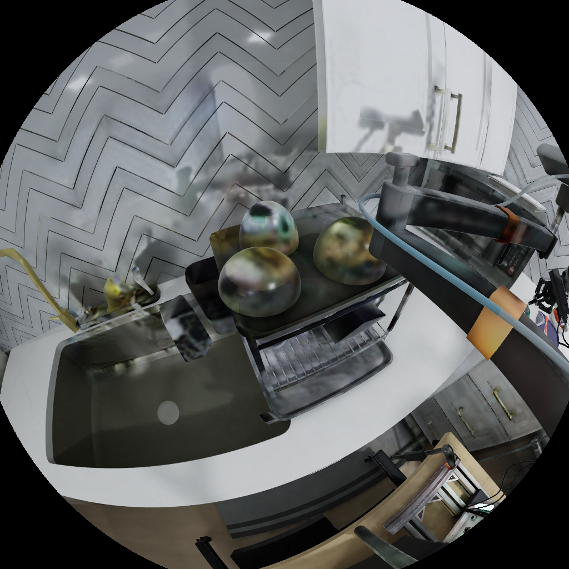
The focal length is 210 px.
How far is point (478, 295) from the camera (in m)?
0.07
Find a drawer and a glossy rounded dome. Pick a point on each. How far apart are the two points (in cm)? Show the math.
Drawer: pixel (463, 418), depth ≈ 52.9 cm
Glossy rounded dome: pixel (263, 273), depth ≈ 22.1 cm
Offset in the image plane ≈ 96.1 cm
Depth offset = 52.9 - 22.1 = 30.8 cm
Total distance = √(offset in the image plane² + depth offset²) = √(96.1² + 30.8²) = 100.9 cm
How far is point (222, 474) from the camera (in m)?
0.26
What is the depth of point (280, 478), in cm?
26.3
